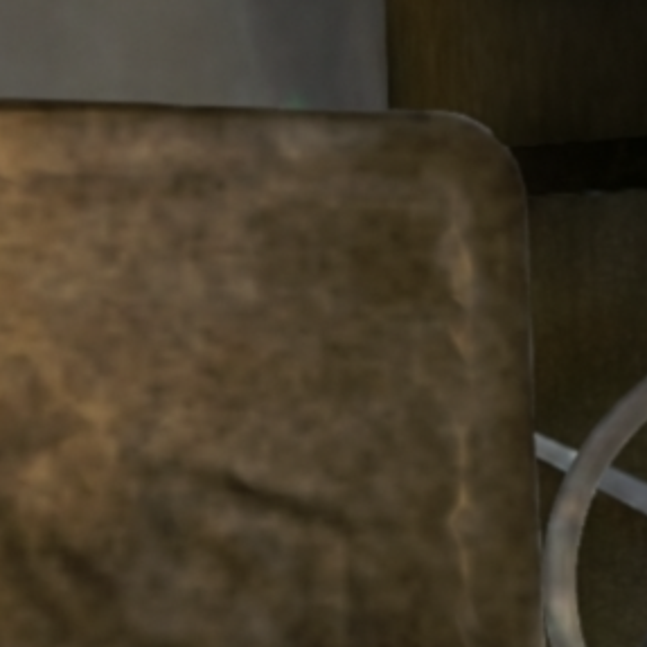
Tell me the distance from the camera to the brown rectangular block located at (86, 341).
Approx. 4.7 cm.

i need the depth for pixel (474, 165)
Approx. 5.5 cm.

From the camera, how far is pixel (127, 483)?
Approx. 4.6 cm.

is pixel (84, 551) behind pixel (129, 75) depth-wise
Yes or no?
No.

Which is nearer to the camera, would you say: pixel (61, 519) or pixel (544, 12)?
Pixel (61, 519).

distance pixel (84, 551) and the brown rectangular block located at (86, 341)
Approx. 1.4 cm.

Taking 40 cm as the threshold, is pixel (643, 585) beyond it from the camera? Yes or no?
Yes.

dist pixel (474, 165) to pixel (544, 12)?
Approx. 109.5 cm.

